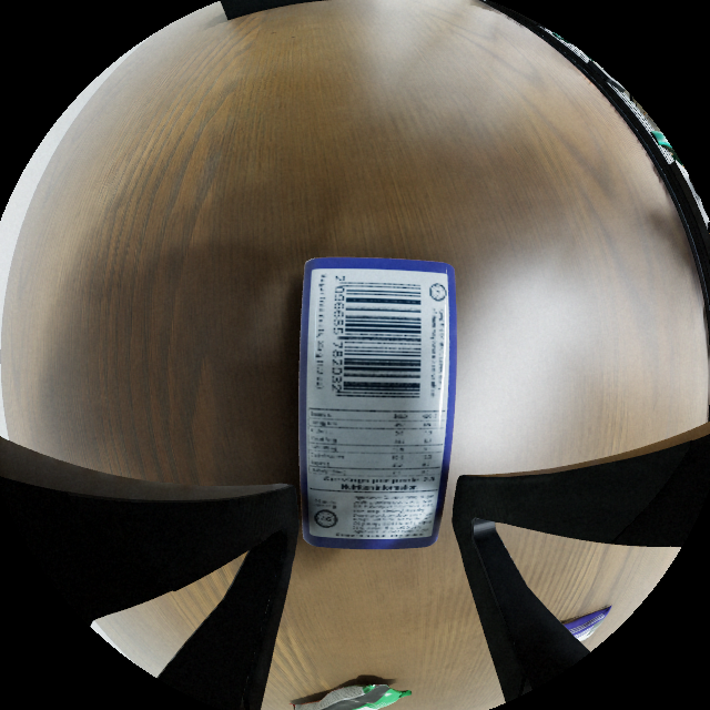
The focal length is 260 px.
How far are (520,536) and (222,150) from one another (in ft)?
0.719

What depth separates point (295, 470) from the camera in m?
0.080

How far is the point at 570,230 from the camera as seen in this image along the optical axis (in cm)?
8.1

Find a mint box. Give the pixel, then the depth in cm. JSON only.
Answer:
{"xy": [384, 306], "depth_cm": 5.9}

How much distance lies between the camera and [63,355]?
3.31 inches

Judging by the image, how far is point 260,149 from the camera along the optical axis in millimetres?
85

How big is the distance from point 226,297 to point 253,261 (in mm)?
16

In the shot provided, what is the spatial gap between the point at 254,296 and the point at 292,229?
27 millimetres

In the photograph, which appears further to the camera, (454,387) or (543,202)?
(543,202)

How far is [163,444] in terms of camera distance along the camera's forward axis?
81 millimetres

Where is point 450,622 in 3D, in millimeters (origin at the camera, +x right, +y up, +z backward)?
(48, -135, -75)

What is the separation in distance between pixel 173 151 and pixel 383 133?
0.112 m

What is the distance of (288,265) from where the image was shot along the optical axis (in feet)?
0.269

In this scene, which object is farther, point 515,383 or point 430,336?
point 515,383

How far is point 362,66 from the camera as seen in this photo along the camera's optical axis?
87mm

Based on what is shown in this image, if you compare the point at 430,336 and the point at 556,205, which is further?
the point at 556,205

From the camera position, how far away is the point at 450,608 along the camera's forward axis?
0.248 feet

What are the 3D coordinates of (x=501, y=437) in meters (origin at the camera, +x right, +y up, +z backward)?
(0.052, -0.029, -0.079)
